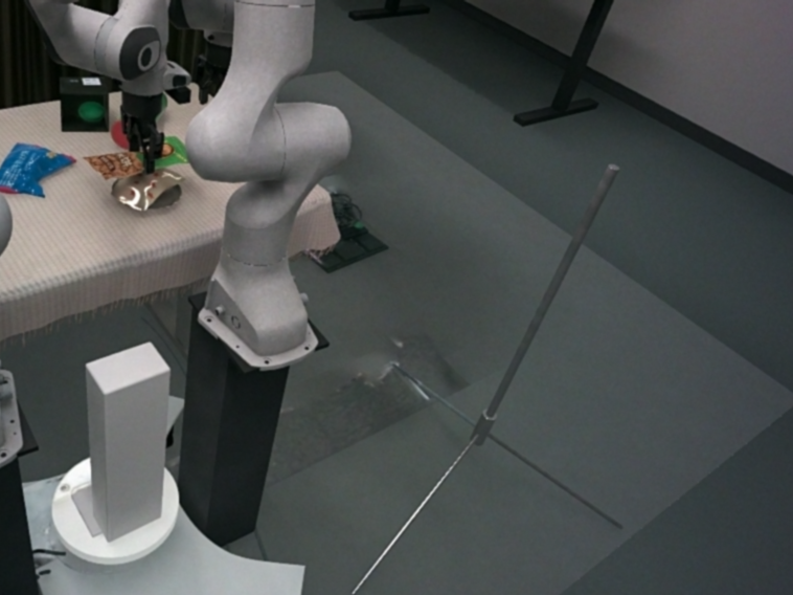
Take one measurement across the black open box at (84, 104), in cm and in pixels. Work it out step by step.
Physical size ≈ 12.4 cm
Edge pixels: (84, 77), (84, 131)
Apparent size = 131 − 77 = 54 px
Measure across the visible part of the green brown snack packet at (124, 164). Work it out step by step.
Physical size ≈ 9.5 cm
Edge pixels: (94, 168), (143, 162)
Apparent size = √((143 − 94)² + (168 − 162)²) = 49 px
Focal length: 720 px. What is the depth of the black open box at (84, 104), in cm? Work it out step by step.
Distance = focal length × physical size / apparent size = 720 × 12.4 / 54 = 165.3 cm
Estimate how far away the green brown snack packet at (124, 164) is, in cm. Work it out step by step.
Distance = focal length × physical size / apparent size = 720 × 9.5 / 49 = 139.6 cm
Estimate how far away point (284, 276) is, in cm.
120.8
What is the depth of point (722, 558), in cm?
190.0
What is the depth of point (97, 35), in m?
1.173
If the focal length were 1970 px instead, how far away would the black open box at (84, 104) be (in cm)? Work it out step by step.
Distance = focal length × physical size / apparent size = 1970 × 12.4 / 54 = 452.4 cm
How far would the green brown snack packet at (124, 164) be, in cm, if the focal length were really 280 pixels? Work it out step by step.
Distance = focal length × physical size / apparent size = 280 × 9.5 / 49 = 54.3 cm
